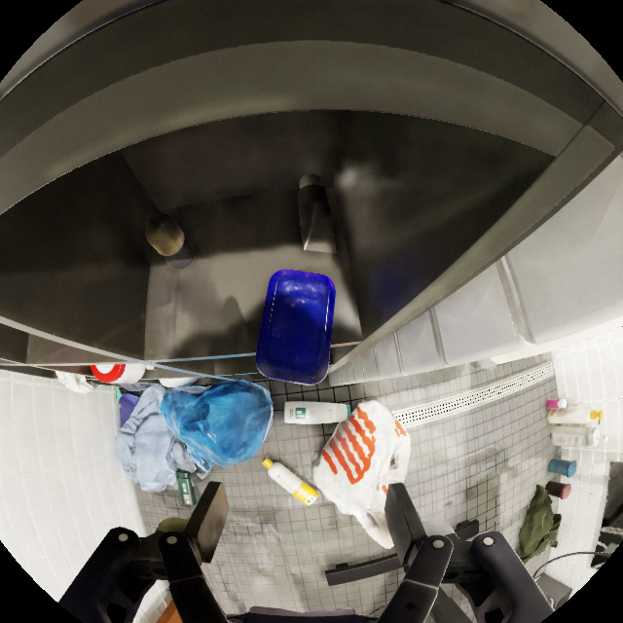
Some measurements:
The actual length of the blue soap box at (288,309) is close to 10.0 centimeters.
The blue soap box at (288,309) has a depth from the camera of 23.5 centimeters.
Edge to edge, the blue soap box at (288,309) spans 6.3 centimeters.
